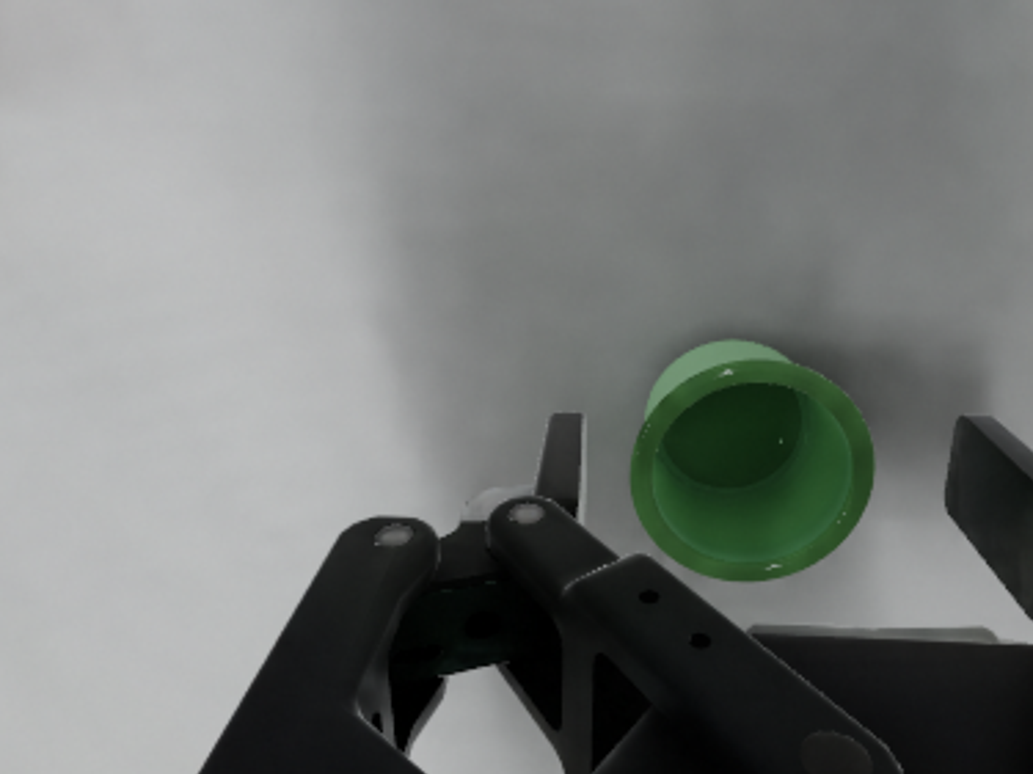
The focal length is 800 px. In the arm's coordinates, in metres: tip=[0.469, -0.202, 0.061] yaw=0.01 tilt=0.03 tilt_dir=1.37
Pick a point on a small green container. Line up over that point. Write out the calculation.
Small green container: pixel (778, 461)
Where the gripper would land: (730, 379)
Offset right in the image ≈ 0.014 m
Offset up in the image ≈ -0.022 m
Image right, in the arm's axes = (cos(yaw), sin(yaw)) = (cos(0.01), sin(0.01)) = (1.000, 0.010)
Image up, in the arm's axes = (-sin(yaw), cos(yaw)) = (-0.010, 1.000)
Move = offset right * image right + offset up * image up = 0.014 * (1.000, 0.010) + (-0.022) * (-0.010, 1.000) = (0.014, -0.022) m
Goal = tip + move = (0.469, -0.202) + (0.014, -0.022) = (0.483, -0.224) m
Distance to move = sqrt(0.014^2 + (-0.022)^2) = 0.026 m
Already lined up (within 0.02 m)? 0.026 >= 0.02, so no
